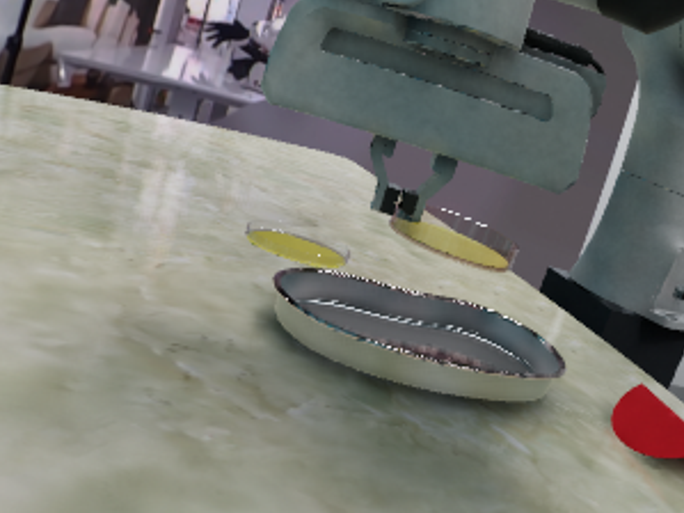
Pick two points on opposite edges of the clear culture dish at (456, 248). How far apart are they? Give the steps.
Real size ≈ 8.0 cm
Edge pixels: (393, 213), (514, 261)
Apparent size = √((514 − 393)² + (261 − 213)²) = 130 px
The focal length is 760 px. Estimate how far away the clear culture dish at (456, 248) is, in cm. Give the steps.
Distance from the camera = focal length × real size / apparent size = 760 × 8.0 / 130 = 46.8 cm
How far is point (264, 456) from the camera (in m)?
0.305
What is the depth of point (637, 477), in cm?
37.3
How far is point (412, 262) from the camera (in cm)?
69.1
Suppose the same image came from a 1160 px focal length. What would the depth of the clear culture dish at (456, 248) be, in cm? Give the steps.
Distance from the camera = focal length × real size / apparent size = 1160 × 8.0 / 130 = 71.4 cm
